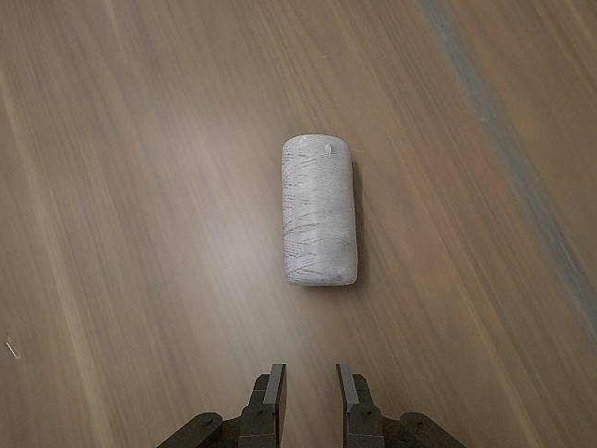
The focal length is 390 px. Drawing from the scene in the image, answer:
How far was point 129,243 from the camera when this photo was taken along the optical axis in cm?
30.7

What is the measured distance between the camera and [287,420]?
10.90 inches

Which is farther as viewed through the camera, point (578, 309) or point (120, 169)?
point (120, 169)

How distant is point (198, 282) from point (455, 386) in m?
0.200

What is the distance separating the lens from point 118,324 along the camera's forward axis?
0.298m

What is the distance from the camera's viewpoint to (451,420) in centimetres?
26.7

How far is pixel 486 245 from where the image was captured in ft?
0.928

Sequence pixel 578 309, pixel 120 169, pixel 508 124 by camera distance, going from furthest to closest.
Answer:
1. pixel 120 169
2. pixel 508 124
3. pixel 578 309

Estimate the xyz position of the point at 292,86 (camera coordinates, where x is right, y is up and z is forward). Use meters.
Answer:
(-0.005, 0.111, 0.315)

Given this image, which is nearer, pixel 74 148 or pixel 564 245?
pixel 564 245

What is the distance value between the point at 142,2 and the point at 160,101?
0.304 ft

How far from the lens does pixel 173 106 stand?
0.321 meters

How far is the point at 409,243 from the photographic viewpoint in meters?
0.288

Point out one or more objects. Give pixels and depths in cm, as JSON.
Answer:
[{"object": "white string roll", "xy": [309, 157], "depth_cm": 25.2}]

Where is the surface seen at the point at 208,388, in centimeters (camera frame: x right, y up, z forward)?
(-6.5, -11.9, 28.5)

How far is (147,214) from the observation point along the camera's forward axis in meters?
0.309

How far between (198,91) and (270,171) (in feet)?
0.298

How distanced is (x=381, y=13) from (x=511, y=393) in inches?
11.97
